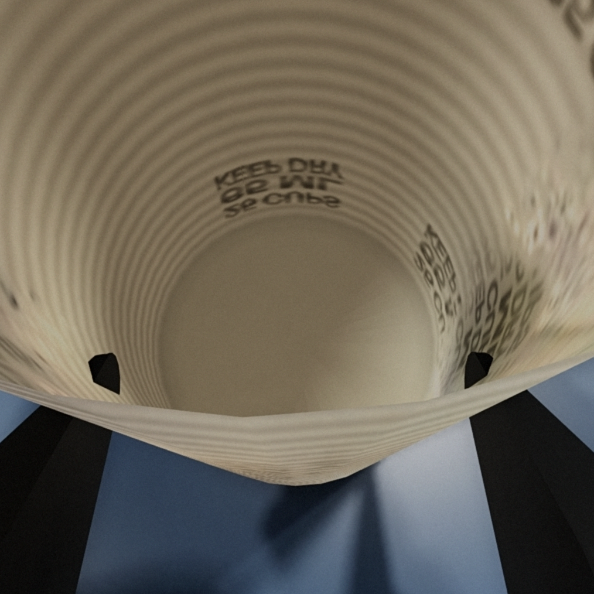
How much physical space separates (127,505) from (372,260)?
68 mm

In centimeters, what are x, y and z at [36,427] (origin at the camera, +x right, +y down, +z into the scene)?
(-2.5, 1.3, 6.4)

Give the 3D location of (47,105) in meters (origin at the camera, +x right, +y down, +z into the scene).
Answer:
(-0.027, -0.020, 0.071)

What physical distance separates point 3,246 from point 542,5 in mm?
55

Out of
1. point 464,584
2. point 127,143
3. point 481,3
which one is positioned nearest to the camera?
point 481,3

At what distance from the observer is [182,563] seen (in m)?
0.121

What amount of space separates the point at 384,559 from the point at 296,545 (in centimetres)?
1.6

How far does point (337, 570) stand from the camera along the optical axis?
121 millimetres

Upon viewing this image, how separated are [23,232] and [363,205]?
7.3 cm

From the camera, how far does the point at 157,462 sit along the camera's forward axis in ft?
0.415

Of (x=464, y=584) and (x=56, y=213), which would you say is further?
(x=464, y=584)

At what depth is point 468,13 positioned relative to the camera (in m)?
0.071

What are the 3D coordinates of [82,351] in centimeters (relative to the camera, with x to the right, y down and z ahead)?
(-2.5, 0.6, 7.7)

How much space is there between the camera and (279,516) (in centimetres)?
12.4

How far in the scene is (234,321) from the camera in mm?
134

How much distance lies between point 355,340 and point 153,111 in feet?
0.208

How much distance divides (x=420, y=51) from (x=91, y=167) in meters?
0.044

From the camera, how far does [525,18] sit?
0.065 meters

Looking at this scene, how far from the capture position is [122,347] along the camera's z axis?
0.103 metres

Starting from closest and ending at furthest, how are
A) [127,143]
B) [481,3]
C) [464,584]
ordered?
[481,3] < [127,143] < [464,584]

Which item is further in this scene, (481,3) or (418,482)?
(418,482)

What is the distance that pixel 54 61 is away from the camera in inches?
2.70
